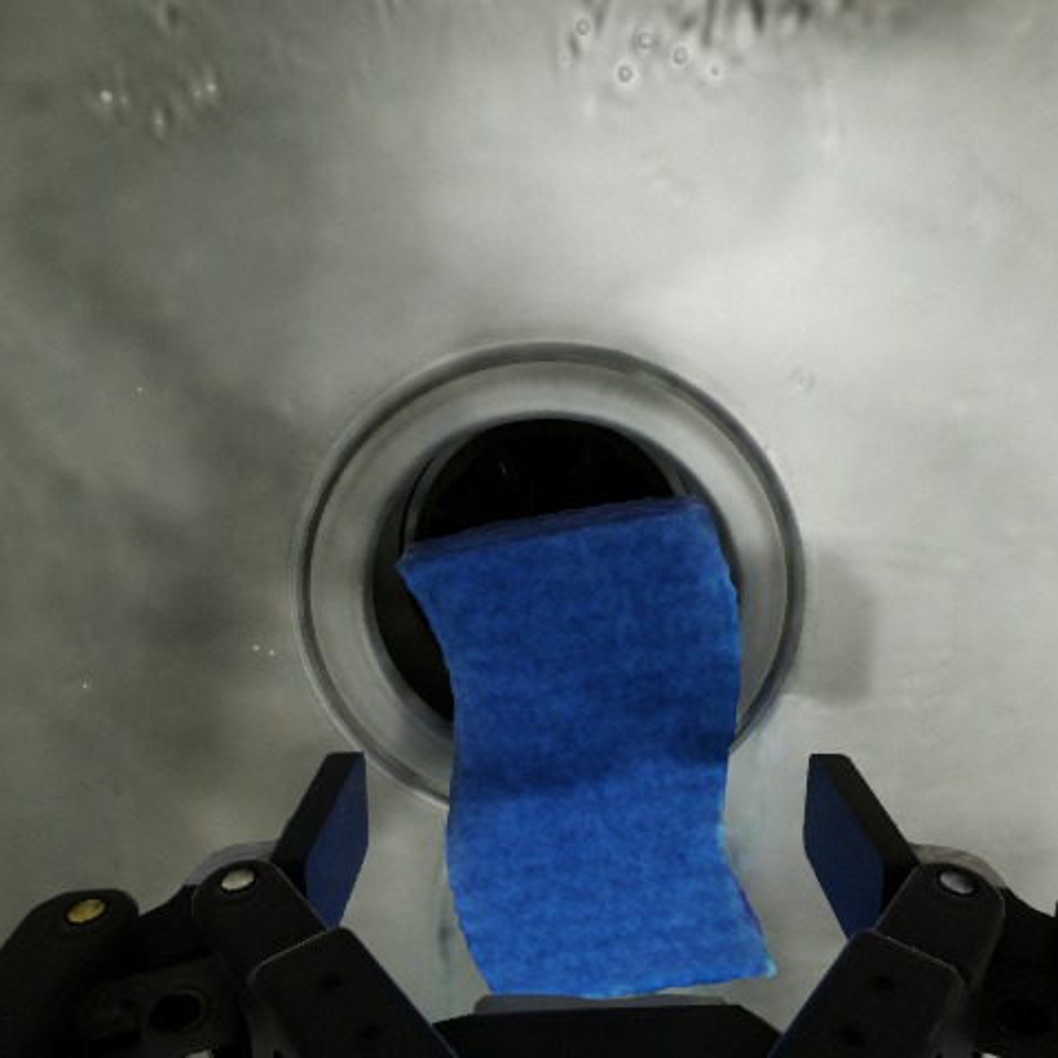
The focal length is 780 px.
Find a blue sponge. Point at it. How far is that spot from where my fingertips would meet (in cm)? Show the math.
Where the fingertips would meet: at (582, 762), depth ≈ 16.8 cm
Blue sponge: at (594, 869), depth ≈ 17.7 cm
Ahead = object depth - fingertip depth = 17.7 - 16.8 = 0.9 cm
Right of the fingertips ≈ 0.3 cm
Down from the fingertips ≈ 2.7 cm
Distance = √(ahead² + right² + down²) = √(0.9² + 0.3² + 2.7²) = 2.9 cm
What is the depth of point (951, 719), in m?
0.190
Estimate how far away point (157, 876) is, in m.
0.197
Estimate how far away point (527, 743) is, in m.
0.172
